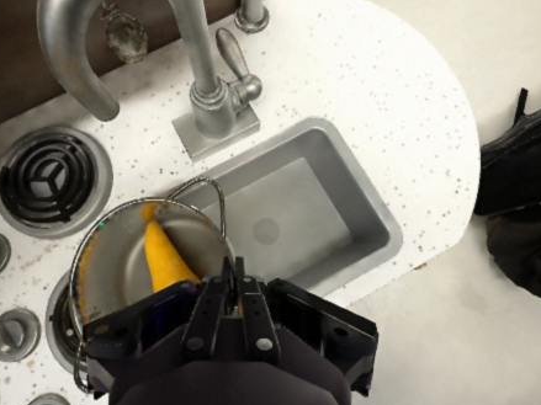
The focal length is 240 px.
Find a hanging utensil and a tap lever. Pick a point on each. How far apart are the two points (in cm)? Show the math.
Hanging utensil: at (134, 46), depth: about 23.8 cm
Tap lever: at (235, 62), depth: about 24.8 cm
Difference across the image: about 9.9 cm
Depth difference = 24.8 - 23.8 = 1.0 cm
Total distance = sqrt(difference across the image^2 + depth difference^2) = sqrt(9.9^2 + 1.0^2) = 10.0 cm
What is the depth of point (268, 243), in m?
0.338
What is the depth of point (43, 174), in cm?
28.4
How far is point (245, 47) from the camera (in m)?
0.312
